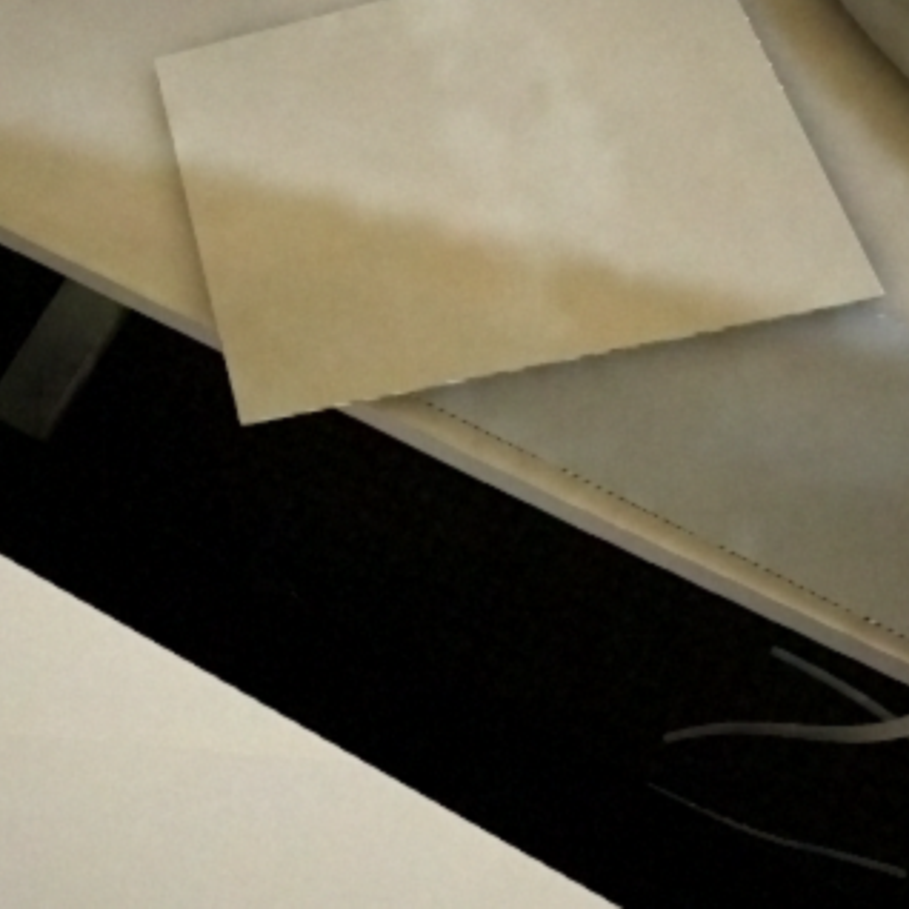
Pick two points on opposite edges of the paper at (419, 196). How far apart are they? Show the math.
Real size ≈ 14.7 cm
Edge pixels: (200, 249), (791, 108)
Size in pixels = √((791 − 200)² + (249 − 108)²) = 608 px
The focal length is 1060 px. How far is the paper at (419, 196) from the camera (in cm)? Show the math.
Depth = focal length × real size / size in pixels = 1060 × 14.7 / 608 = 25.6 cm
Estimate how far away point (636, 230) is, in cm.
24.8
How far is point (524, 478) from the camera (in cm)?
23.6
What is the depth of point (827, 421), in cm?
23.1
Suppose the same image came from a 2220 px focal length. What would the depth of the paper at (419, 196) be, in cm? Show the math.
Depth = focal length × real size / size in pixels = 2220 × 14.7 / 608 = 53.7 cm
